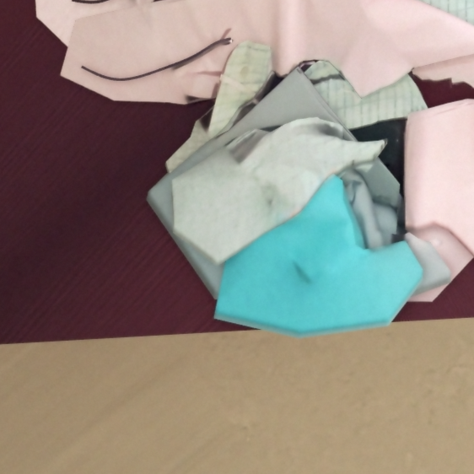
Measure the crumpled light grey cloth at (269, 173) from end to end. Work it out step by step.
Actual size ≈ 25.8 cm
Endpoints: (177, 236), (341, 125)
Size in pixels = √((341 − 177)² + (236 − 125)²) = 198 px
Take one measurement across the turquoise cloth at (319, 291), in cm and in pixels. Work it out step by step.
Actual size ≈ 15.8 cm
Endpoints: (270, 231), (351, 330)
Size in pixels = √((351 − 270)² + (330 − 231)²) = 128 px
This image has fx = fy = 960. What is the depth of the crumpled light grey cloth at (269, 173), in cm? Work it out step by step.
Distance from the camera = focal length × actual size / size in pixels = 960 × 25.8 / 198 = 125.1 cm
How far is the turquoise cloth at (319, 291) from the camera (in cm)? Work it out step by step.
Distance from the camera = focal length × actual size / size in pixels = 960 × 15.8 / 128 = 118.5 cm
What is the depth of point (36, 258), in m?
1.383
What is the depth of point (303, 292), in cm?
118.7
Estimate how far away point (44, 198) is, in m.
1.394
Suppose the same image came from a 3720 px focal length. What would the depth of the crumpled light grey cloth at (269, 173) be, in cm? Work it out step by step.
Distance from the camera = focal length × actual size / size in pixels = 3720 × 25.8 / 198 = 484.7 cm
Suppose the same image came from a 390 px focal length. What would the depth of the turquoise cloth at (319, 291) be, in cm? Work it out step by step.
Distance from the camera = focal length × actual size / size in pixels = 390 × 15.8 / 128 = 48.1 cm
